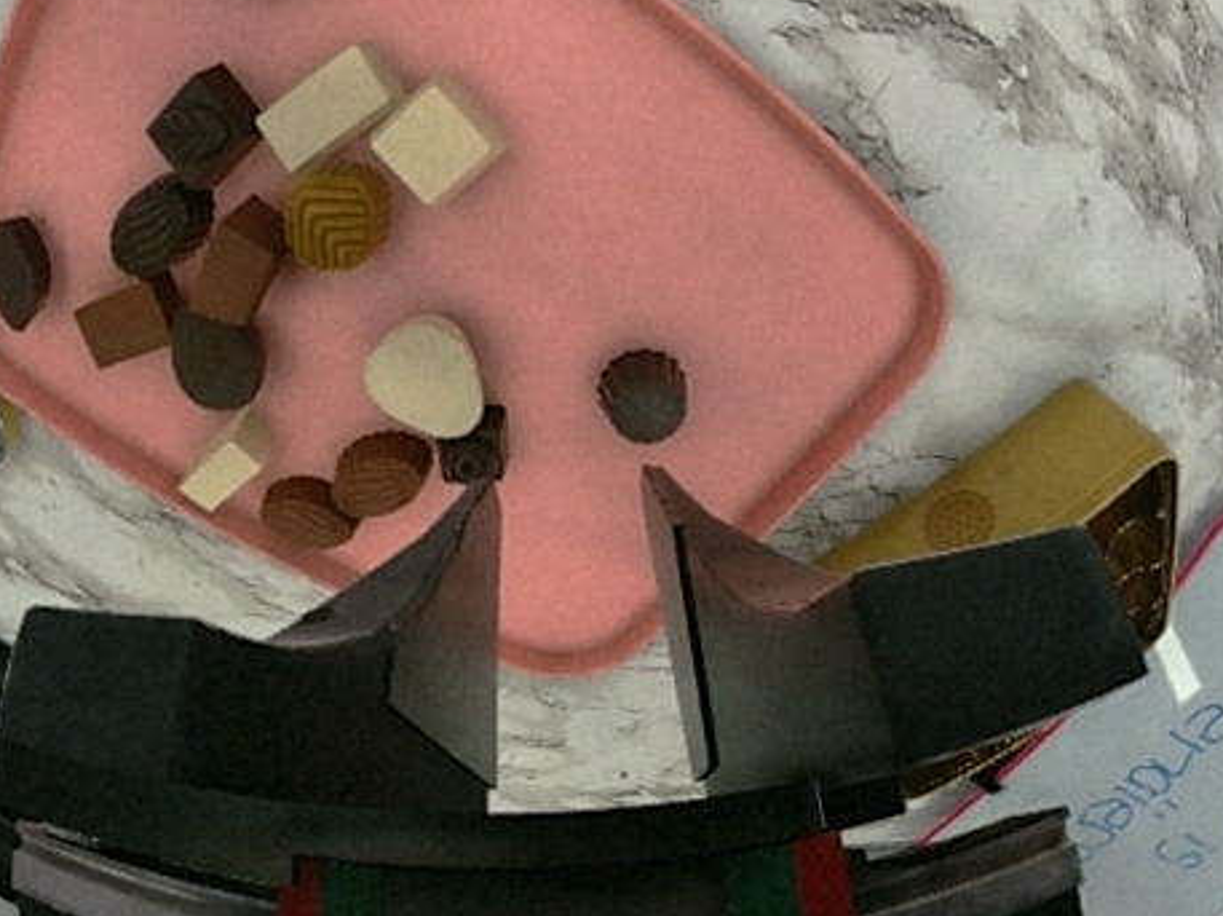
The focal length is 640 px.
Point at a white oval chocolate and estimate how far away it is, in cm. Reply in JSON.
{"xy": [429, 378], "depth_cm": 17.5}
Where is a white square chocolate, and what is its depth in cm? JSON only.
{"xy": [421, 145], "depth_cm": 14.3}
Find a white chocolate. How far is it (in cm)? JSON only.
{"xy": [327, 124], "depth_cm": 13.9}
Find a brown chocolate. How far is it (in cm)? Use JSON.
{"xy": [244, 253], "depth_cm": 14.0}
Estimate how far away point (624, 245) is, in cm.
17.7
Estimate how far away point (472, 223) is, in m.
0.17
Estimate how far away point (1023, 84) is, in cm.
16.1
